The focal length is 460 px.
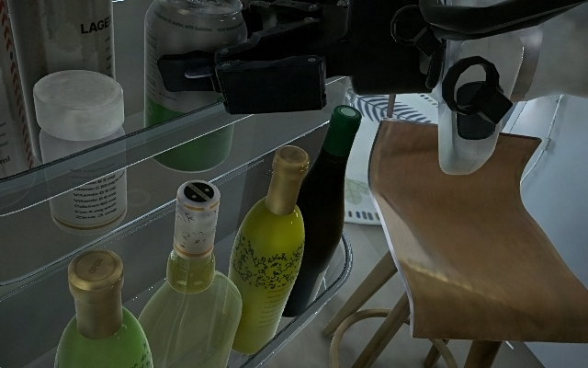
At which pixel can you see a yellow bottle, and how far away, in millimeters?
(265,247), 412 millimeters

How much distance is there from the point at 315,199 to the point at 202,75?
22.4cm

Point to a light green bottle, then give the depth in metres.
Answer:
[85, 347], 0.279 metres

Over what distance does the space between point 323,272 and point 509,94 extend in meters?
0.333

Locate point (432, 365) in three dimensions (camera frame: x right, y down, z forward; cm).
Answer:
(38.3, 50.3, 128.0)

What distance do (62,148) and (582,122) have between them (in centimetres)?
130.9

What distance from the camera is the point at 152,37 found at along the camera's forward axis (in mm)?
284

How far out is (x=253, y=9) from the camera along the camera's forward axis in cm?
33.9

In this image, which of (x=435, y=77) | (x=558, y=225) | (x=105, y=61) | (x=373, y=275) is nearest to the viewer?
(x=435, y=77)

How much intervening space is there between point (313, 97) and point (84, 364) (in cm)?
21.1

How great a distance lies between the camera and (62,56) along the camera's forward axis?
26.0 centimetres

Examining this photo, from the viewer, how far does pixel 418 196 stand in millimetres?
925

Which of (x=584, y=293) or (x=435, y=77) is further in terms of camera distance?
(x=584, y=293)

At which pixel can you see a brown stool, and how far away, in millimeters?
(504,280), 778 millimeters

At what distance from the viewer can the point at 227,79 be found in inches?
9.81

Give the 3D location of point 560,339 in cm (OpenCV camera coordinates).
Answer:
(42.4, 24.7, 73.3)

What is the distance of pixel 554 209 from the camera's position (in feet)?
4.273

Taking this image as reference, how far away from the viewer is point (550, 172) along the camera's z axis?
130.1 centimetres

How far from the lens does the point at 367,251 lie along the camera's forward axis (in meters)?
1.621

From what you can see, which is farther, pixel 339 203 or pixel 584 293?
pixel 584 293
